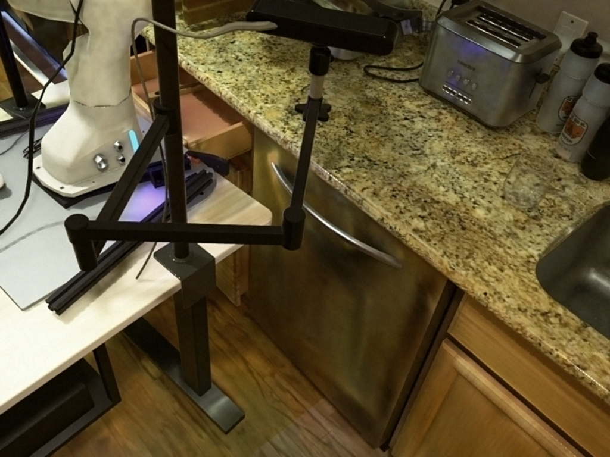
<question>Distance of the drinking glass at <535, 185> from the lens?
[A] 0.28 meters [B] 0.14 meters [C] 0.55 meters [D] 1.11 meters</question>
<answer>D</answer>
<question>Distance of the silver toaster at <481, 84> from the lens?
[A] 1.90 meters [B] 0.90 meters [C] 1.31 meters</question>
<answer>C</answer>
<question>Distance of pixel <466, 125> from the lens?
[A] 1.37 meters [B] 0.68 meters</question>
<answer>A</answer>
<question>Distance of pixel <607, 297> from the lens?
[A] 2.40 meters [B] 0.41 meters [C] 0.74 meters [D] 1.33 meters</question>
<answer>D</answer>
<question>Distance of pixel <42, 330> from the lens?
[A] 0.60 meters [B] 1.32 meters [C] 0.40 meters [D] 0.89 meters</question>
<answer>D</answer>
